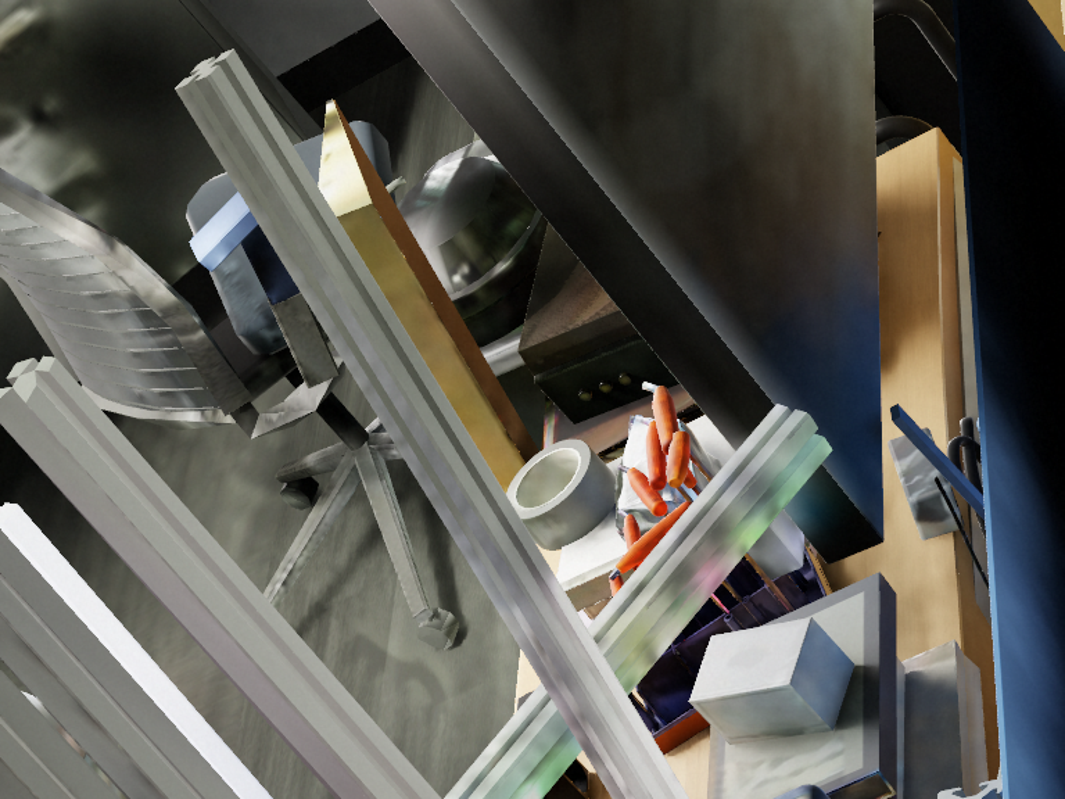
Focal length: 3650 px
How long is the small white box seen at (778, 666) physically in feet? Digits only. 0.4
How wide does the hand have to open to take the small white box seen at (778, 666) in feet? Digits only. 0.3
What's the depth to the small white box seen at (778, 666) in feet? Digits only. 9.9
